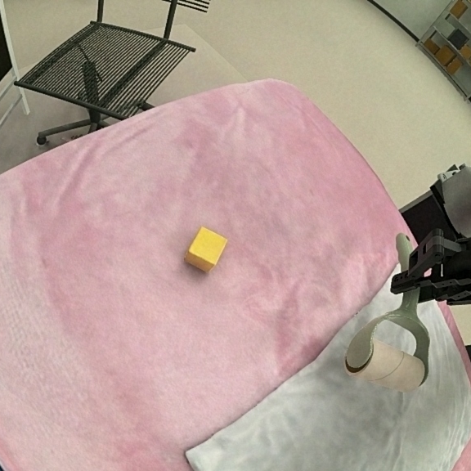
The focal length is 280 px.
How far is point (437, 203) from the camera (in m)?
0.47
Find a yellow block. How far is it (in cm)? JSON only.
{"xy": [201, 244], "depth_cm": 28.8}
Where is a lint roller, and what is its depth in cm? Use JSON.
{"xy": [410, 299], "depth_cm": 25.0}
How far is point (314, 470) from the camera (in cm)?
24.5
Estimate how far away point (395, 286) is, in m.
0.26
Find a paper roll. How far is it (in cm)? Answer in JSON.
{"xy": [401, 376], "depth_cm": 22.4}
